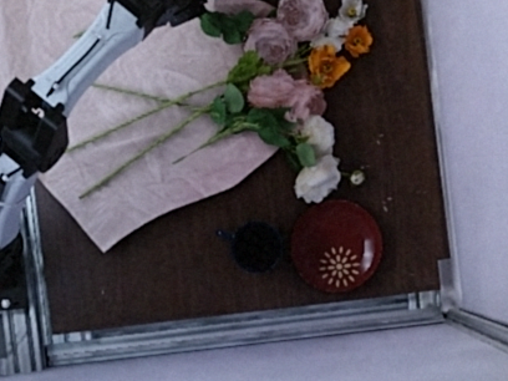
the white peony spray at <320, 177> to the dark blue cup at <260, 238> straight line (metres): 0.16
the red dish physical width (metres): 0.16
sensor-to-white poppy spray at <351, 14> distance (metres): 1.67
distance between the orange poppy spray at <335, 69> and the white poppy spray at <351, 14> (metres): 0.10
the white peony spray at <320, 177> camera range (metres): 1.63
